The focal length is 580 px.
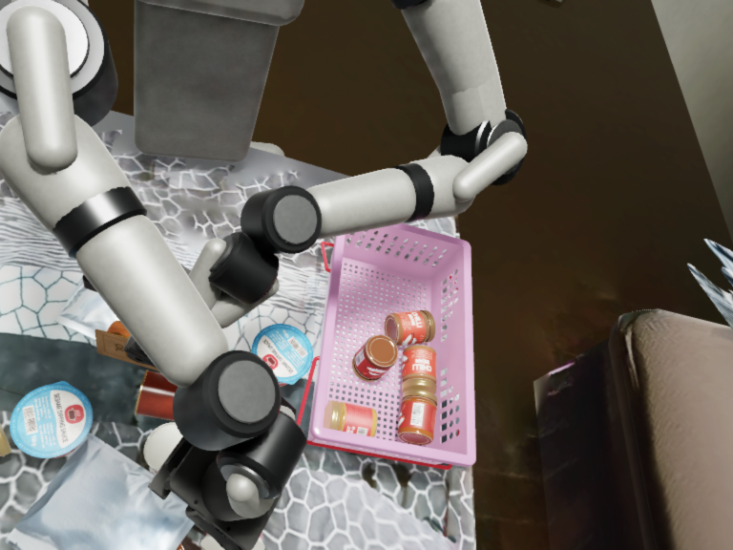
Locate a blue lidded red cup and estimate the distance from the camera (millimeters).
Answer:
[37,430], 611 millimeters

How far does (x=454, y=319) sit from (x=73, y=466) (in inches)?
20.50

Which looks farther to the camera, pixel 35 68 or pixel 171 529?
pixel 171 529

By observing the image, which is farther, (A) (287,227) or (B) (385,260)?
(B) (385,260)

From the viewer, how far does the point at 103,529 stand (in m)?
0.589

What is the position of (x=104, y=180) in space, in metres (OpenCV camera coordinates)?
(-0.183, -0.066, 0.397)

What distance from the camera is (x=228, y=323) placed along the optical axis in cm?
57.7

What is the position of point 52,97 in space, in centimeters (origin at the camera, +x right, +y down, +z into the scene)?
(-20.6, -11.6, 37.2)

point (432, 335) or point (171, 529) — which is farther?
point (432, 335)

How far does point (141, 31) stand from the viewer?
26.47 inches

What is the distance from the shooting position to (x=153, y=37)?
67.6 cm

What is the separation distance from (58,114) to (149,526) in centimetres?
43.3

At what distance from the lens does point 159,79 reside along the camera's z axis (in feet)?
2.400

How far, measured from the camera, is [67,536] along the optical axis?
587mm

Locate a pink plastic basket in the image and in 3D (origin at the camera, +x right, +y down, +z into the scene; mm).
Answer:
(461, 347), at (130, 99, 799)

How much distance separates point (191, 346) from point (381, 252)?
52.4 cm

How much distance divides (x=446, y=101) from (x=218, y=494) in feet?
1.558

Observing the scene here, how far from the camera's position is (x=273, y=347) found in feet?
2.459

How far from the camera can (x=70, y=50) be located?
1.296ft
